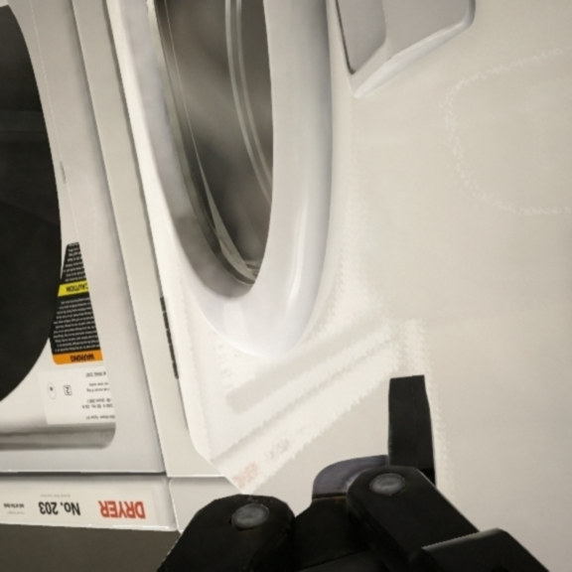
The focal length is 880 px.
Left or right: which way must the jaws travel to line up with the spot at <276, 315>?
Left

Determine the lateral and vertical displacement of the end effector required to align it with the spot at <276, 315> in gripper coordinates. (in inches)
2.9 inches left, 1.3 inches down

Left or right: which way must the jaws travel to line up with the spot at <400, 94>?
Left

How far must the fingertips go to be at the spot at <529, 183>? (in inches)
1.7 inches

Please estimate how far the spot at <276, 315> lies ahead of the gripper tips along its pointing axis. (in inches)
6.0 inches

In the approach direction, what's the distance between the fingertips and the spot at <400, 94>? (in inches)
2.3 inches

